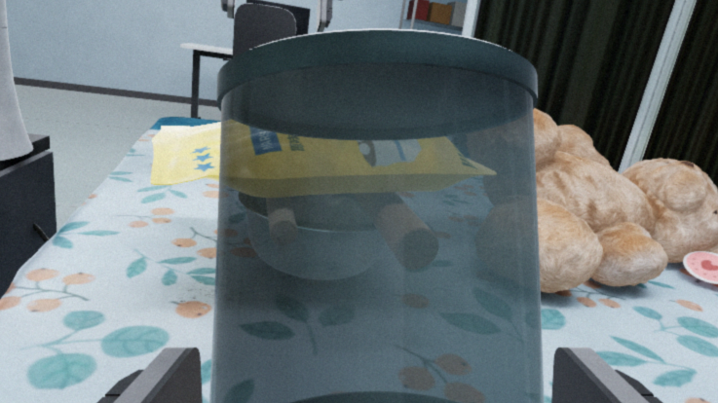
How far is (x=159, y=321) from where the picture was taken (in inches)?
11.79

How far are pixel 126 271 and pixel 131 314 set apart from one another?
0.203ft

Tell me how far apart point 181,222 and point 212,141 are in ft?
0.518

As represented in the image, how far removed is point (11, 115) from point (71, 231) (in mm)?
232

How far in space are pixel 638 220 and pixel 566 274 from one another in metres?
0.177

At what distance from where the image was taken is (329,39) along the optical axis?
8.8 cm

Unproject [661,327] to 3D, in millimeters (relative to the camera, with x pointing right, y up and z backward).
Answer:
(252, -105, -389)

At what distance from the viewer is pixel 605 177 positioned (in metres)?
0.491

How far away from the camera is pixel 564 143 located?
589 mm

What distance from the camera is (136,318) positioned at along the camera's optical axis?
0.981 ft

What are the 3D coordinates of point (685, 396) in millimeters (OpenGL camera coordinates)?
(212, -127, -302)

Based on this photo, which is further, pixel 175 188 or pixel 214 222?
pixel 175 188

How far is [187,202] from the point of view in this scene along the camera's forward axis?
508 millimetres

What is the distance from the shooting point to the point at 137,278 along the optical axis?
13.58 inches

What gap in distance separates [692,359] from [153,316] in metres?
0.386

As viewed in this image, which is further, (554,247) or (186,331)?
(554,247)

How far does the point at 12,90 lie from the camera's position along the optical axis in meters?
0.537

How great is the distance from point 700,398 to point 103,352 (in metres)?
0.370

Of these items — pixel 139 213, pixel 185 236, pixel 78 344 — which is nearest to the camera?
pixel 78 344

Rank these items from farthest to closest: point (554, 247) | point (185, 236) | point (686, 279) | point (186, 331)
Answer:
point (686, 279) → point (185, 236) → point (554, 247) → point (186, 331)

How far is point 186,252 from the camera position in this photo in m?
0.396

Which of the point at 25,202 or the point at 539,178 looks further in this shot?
the point at 25,202

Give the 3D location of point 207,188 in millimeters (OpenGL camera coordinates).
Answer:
(-181, 16, -564)
